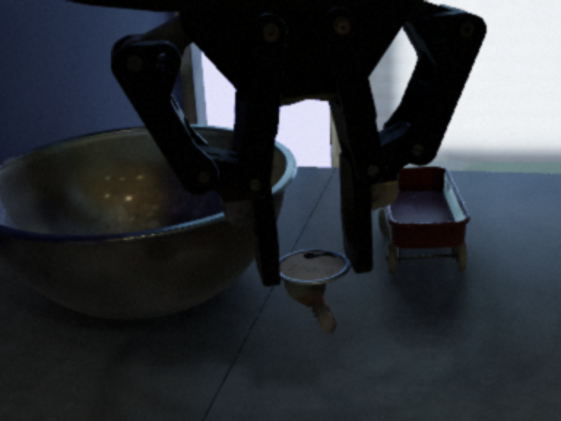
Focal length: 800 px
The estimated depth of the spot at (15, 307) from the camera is 19.6 in.
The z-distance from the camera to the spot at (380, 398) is 15.4 in.
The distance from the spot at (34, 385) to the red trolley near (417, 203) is 10.7 in.
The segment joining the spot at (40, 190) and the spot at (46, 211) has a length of 0.6 in.
